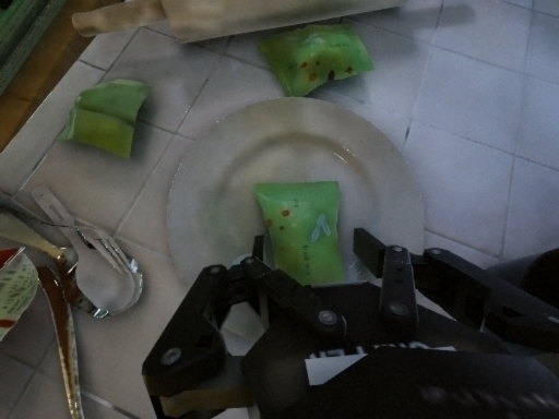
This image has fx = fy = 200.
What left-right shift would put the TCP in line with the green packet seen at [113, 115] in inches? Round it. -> 7 inches to the left.
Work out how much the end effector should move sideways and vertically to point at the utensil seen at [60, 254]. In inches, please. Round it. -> 8 inches to the left; 0 inches down.
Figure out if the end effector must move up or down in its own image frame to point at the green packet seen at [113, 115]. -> Up.
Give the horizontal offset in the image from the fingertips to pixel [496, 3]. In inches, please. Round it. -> 10 inches to the right.
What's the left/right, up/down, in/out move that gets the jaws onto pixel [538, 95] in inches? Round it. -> 11 inches to the right; 5 inches up; 3 inches forward.
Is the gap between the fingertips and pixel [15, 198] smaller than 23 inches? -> Yep.
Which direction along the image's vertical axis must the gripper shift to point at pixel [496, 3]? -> Up.
